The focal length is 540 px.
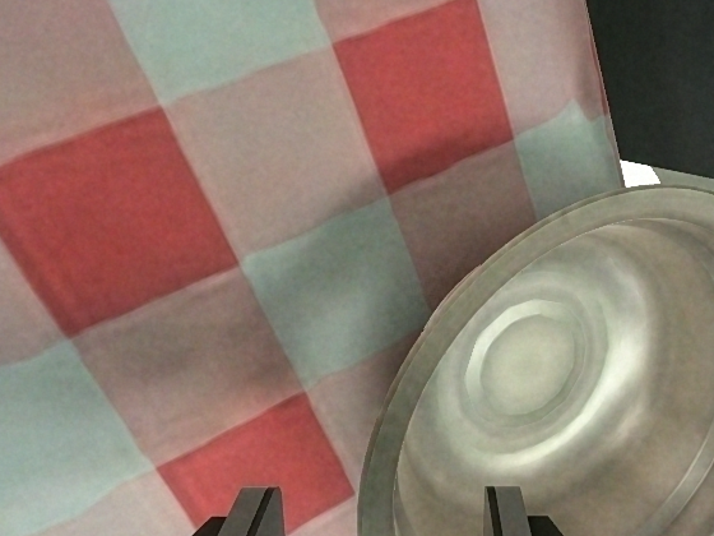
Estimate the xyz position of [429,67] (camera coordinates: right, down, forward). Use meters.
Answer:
(0.019, -0.052, 0.133)

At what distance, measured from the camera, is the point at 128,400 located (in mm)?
143

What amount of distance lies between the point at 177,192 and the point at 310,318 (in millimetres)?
46

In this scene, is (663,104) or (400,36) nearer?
(400,36)

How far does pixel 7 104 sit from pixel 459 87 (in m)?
0.10

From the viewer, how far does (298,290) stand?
14.4cm

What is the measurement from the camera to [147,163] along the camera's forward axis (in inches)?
4.96

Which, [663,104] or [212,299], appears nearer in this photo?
[212,299]

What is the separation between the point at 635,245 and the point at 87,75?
0.14 m

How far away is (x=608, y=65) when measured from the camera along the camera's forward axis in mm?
338

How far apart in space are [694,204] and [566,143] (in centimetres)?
4.6

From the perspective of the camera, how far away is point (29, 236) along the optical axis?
0.413ft

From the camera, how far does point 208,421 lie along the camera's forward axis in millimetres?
150

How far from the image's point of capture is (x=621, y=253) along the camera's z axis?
15.5 cm

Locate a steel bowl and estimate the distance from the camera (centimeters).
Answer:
(641, 407), 17.7 centimeters

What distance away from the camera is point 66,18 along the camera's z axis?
0.11 meters

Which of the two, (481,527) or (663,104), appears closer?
(481,527)

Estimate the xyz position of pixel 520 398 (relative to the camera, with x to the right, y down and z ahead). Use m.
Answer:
(0.054, 0.042, 0.173)
